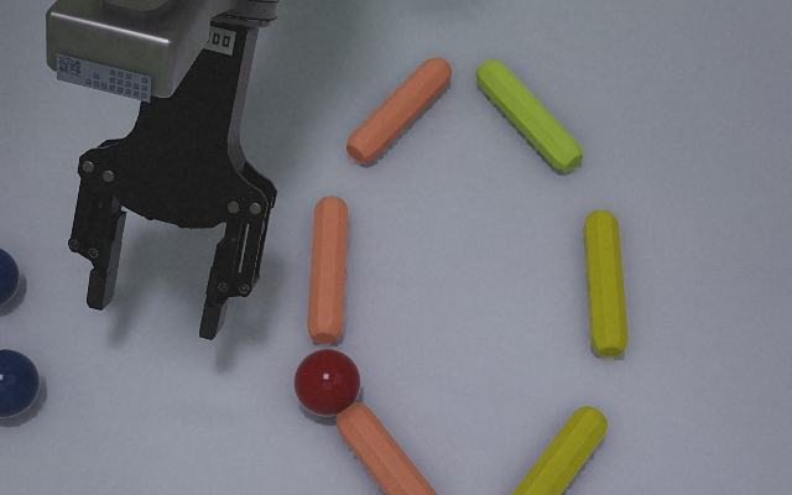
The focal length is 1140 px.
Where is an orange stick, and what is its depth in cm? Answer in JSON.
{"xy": [376, 460], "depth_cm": 55.6}
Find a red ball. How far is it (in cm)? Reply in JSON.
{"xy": [313, 383], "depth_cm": 55.9}
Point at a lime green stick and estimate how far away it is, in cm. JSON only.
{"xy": [529, 109], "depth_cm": 66.3}
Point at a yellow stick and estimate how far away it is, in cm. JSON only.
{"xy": [555, 458], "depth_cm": 55.9}
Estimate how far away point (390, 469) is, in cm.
55.2
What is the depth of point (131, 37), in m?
0.38
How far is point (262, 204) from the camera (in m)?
0.52
